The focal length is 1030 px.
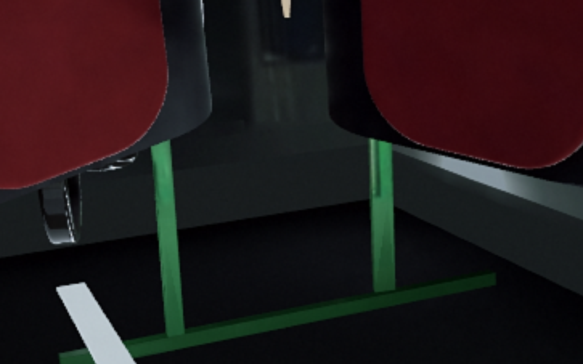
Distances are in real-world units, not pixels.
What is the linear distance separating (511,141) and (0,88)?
5.7cm

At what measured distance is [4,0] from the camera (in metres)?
0.112

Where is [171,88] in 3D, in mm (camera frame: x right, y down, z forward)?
(-16, -12, 134)

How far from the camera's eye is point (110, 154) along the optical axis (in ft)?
0.417

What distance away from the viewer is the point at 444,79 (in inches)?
4.64

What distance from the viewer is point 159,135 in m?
0.134

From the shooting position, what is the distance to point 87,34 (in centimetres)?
12.0

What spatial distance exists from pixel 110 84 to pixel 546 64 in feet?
0.168

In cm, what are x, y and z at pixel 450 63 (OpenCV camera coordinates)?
(1.8, -1.4, 11.7)

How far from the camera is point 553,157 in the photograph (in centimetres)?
11.3

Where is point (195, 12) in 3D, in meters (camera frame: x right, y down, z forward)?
(-0.013, -0.022, 0.135)

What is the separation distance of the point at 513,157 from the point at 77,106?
0.051 m

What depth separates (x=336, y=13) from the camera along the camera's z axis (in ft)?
0.422

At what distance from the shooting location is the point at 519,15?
109 millimetres

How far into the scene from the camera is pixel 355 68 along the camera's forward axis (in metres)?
0.129

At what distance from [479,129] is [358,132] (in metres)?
0.020
